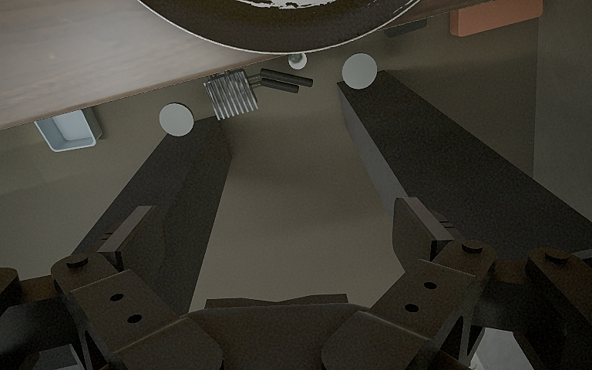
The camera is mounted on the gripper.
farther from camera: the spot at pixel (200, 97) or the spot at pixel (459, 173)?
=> spot at pixel (200, 97)
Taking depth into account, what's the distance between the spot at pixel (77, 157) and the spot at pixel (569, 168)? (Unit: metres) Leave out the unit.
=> 1.430
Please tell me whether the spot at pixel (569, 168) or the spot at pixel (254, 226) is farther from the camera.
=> spot at pixel (254, 226)
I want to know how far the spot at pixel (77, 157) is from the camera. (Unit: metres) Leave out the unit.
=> 1.205
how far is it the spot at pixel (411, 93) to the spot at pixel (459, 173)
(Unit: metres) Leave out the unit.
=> 0.396
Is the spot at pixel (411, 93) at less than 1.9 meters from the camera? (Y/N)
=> Y
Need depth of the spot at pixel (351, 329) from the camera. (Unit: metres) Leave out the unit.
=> 0.063
